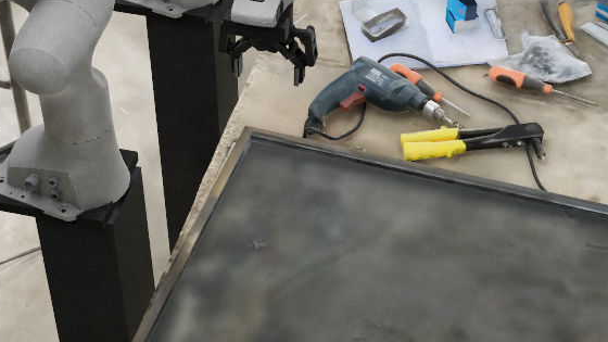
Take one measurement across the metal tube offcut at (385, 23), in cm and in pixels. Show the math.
True size ≈ 9.2 cm
Endpoints: (363, 33), (406, 16)
Size in pixels = √((406 - 363)² + (33 - 16)²) = 46 px
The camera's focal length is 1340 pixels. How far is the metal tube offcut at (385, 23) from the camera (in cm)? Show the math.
Depth = focal length × true size / size in pixels = 1340 × 9.2 / 46 = 268.0 cm
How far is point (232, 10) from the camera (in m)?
1.858
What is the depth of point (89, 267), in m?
2.304
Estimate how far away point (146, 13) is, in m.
2.636
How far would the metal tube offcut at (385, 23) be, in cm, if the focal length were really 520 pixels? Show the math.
Depth = focal length × true size / size in pixels = 520 × 9.2 / 46 = 104.0 cm
